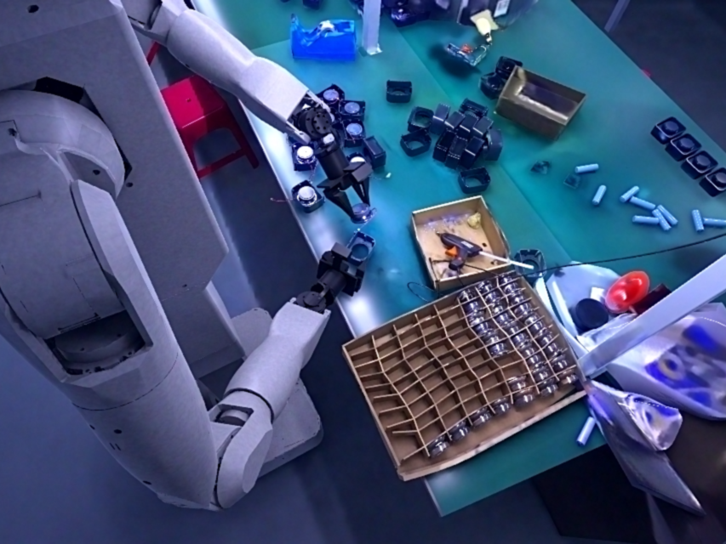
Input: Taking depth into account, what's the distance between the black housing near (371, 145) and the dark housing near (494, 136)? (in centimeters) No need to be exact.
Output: 35 cm
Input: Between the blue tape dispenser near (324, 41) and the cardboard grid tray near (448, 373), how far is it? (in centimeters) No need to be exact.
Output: 110 cm
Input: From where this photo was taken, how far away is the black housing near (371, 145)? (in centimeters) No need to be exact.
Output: 136 cm
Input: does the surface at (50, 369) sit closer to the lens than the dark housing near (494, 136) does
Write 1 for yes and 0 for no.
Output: 1
